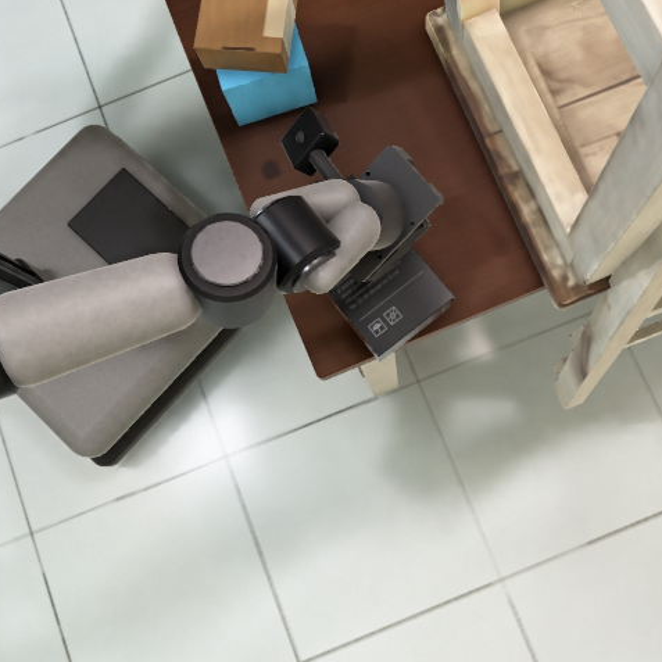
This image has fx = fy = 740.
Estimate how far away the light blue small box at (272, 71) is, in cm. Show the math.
True size ≈ 8.5 cm
Opposite edges: (222, 88), (307, 61)
Apparent size = √((307 − 222)² + (88 − 61)²) = 89 px
Distance = focal length × true size ÷ apparent size = 740 × 8.5 ÷ 89 = 70.7 cm
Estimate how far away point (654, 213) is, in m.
0.480
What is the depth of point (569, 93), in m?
0.731
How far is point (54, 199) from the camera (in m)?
1.378
